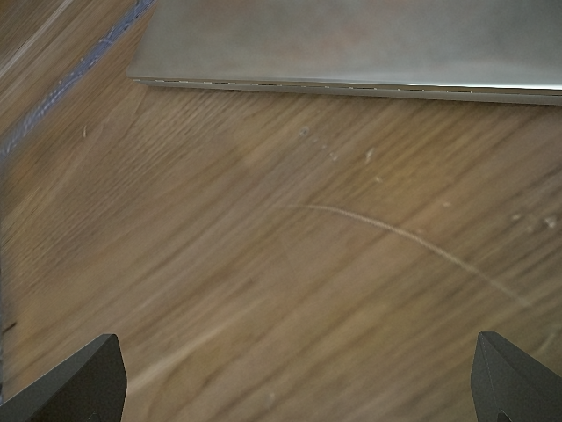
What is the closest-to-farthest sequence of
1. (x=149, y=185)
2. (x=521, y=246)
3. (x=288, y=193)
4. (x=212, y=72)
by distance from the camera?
(x=521, y=246)
(x=288, y=193)
(x=212, y=72)
(x=149, y=185)

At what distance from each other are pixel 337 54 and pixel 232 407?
5.70 inches

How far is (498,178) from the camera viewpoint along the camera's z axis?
0.187m

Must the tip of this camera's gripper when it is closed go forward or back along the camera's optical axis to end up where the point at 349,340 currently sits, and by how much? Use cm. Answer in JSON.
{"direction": "forward", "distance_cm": 8.5}

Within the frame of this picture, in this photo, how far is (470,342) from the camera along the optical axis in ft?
0.565

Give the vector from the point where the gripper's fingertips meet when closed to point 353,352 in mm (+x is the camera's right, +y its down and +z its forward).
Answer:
(22, 20, 83)

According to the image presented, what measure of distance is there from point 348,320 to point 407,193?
0.168 ft

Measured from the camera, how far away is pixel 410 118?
8.52 inches

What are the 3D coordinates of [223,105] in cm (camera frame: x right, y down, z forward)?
(-3.0, -5.5, 28.8)

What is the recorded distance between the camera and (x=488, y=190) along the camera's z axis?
0.187 metres

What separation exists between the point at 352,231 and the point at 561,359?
0.274 ft

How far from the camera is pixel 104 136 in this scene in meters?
0.345

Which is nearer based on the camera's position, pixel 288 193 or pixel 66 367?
pixel 66 367

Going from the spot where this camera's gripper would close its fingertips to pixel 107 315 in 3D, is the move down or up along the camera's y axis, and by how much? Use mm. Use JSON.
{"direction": "down", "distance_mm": 23}

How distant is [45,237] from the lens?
341mm

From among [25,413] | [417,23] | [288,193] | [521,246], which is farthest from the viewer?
[288,193]

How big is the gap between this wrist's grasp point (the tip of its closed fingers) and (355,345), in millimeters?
88

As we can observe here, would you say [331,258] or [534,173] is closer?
[534,173]

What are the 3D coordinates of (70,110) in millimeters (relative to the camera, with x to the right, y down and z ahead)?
(-145, -69, 384)

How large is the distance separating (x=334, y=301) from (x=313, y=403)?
37 millimetres

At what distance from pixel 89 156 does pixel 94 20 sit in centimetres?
12.9

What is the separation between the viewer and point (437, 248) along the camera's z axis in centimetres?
19.0

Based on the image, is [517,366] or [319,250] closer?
[517,366]

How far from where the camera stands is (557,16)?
0.173 metres

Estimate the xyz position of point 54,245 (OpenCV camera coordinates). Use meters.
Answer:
(-0.135, 0.021, 0.332)

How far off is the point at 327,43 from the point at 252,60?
4.1 cm

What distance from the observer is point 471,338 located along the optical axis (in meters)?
0.172
